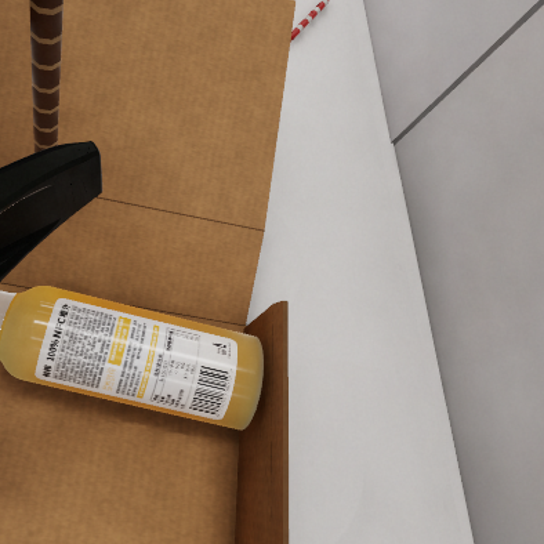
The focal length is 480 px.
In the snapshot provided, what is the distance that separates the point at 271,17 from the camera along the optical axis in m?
0.314

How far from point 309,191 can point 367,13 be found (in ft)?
0.836

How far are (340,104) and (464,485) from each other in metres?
0.312

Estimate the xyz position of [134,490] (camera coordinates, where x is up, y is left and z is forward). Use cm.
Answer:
(-12.1, 8.0, 28.5)

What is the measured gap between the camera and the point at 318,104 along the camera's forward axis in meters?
0.451

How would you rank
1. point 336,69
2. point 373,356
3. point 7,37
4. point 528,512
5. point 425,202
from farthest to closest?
point 336,69 → point 425,202 → point 373,356 → point 528,512 → point 7,37

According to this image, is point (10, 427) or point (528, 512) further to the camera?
point (528, 512)

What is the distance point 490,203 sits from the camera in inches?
14.08

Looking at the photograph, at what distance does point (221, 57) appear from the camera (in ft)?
1.009

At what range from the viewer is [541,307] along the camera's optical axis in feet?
1.049

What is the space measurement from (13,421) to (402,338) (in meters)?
0.272

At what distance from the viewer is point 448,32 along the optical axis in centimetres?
40.3

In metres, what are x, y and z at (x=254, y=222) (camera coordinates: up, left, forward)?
(0.036, 0.014, 0.334)

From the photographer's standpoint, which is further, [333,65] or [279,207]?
[333,65]

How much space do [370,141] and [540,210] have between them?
0.560 feet

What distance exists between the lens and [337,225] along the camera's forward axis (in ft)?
1.339

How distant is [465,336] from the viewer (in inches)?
14.66
